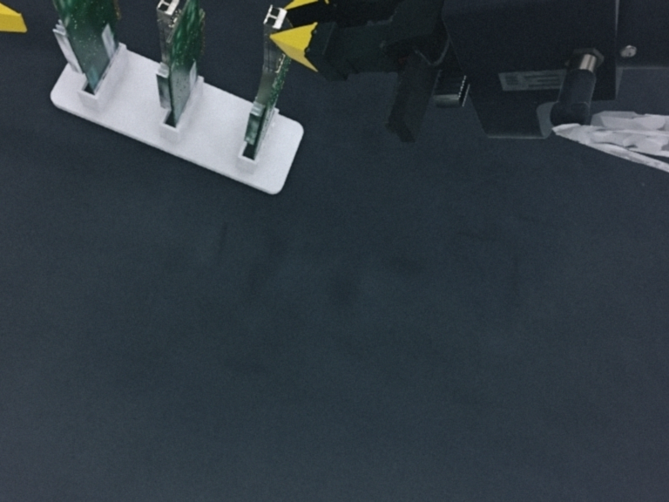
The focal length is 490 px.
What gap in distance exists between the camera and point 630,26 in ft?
0.615

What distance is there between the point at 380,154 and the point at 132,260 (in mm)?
267

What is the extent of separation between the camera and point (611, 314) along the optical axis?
544 mm

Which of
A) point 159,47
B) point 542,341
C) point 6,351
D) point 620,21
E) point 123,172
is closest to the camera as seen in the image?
point 620,21

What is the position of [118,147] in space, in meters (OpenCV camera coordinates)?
(-0.202, -0.096, 0.439)

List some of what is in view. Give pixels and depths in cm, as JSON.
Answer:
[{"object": "network port card", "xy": [170, 90], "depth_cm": 37.2}, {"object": "silver optical module", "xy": [277, 14], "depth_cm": 28.6}]

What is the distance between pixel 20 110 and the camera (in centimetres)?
42.2

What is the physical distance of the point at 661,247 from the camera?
582 mm

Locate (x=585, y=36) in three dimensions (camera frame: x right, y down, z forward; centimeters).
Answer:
(9.5, -8.2, 19.4)

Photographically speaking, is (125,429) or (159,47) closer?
(125,429)

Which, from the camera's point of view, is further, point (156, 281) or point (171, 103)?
point (156, 281)

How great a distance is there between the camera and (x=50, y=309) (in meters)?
0.394

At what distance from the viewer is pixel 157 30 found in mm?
475

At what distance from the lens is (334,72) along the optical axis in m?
0.270

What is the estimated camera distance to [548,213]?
1.809 feet

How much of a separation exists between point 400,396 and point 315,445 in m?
0.091

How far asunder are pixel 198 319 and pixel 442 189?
0.926ft

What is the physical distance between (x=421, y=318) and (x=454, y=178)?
156 millimetres
